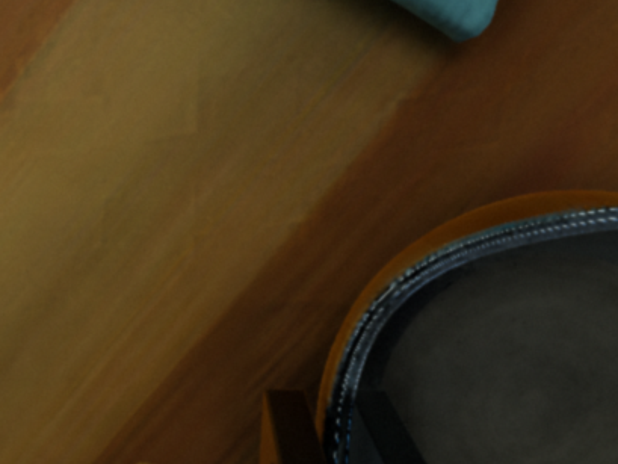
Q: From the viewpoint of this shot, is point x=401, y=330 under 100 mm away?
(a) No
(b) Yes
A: a
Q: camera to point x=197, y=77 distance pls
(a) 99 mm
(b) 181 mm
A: b
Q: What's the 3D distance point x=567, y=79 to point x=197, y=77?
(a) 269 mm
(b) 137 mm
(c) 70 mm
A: c
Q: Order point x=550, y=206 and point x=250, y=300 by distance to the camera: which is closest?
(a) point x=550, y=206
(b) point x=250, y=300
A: a
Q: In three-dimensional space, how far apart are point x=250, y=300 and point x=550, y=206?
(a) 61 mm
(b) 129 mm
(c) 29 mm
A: a
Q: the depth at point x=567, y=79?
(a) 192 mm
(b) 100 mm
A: a
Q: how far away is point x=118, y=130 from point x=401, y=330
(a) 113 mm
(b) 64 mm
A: b
